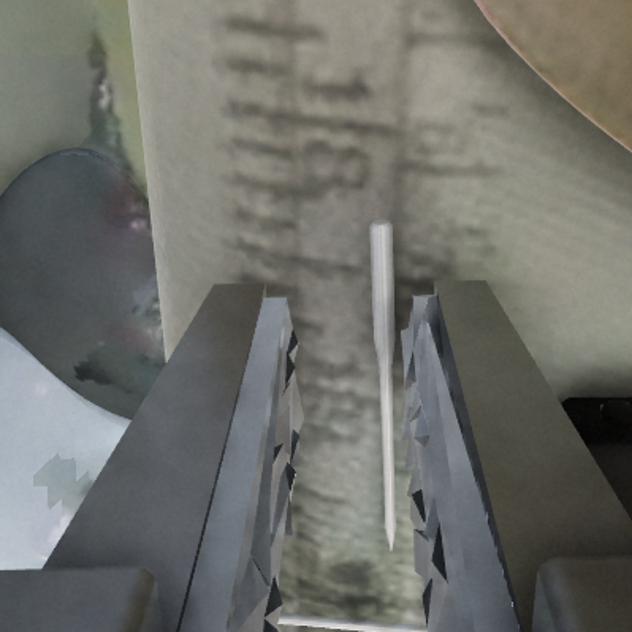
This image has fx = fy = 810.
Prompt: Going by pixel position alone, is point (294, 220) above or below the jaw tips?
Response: above

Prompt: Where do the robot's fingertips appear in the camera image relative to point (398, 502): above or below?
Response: above

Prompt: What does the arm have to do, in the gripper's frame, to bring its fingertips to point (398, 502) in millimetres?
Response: right: 5 / down: 21 / forward: 9

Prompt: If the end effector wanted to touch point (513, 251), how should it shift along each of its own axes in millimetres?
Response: right: 15 / up: 9 / forward: 7

